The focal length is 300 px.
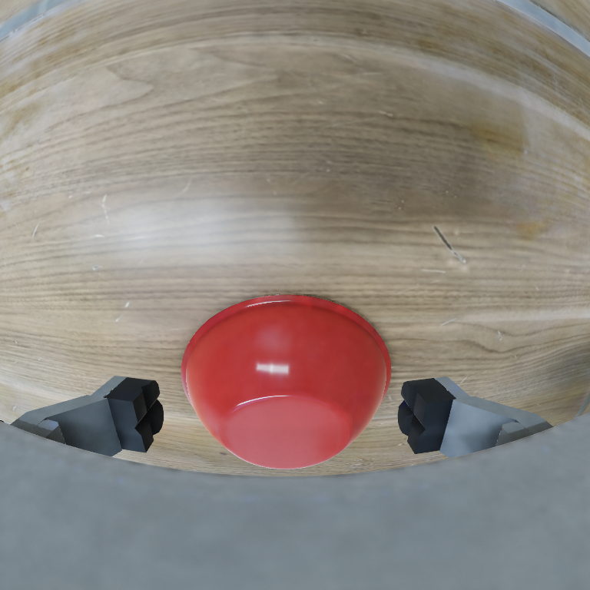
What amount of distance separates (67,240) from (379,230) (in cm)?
21.1

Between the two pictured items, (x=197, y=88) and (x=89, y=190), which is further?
(x=89, y=190)

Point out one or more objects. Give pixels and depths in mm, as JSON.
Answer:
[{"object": "red dish", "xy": [313, 364], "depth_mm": 168}]

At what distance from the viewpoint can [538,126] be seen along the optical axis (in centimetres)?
13.5

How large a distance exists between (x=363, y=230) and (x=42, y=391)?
356mm

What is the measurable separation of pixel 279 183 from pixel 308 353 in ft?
0.321

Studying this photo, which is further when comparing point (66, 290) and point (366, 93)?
point (66, 290)

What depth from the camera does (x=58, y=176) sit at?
0.470 ft

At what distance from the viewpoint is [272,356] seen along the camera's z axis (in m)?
0.168

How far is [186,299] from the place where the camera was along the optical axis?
0.188 metres

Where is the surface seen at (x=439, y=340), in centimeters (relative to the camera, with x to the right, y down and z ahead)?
(11.2, 3.5, 21.1)

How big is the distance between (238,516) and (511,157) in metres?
0.226

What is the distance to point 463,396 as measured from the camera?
0.228 ft

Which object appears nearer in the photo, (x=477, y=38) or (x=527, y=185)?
(x=477, y=38)

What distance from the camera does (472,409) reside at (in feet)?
0.207

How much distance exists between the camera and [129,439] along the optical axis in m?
0.069

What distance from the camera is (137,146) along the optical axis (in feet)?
0.465

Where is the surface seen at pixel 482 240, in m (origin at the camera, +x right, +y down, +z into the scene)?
(0.128, -0.037, 0.174)
